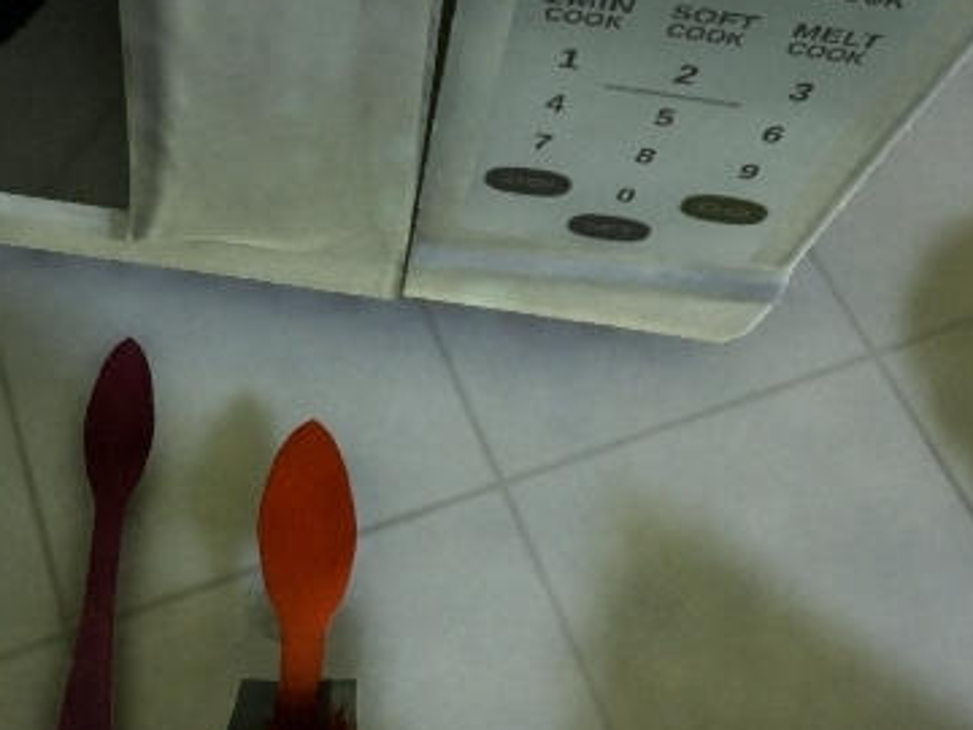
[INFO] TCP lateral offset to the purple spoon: Left by 4.9 cm
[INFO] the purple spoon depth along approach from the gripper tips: 3.9 cm
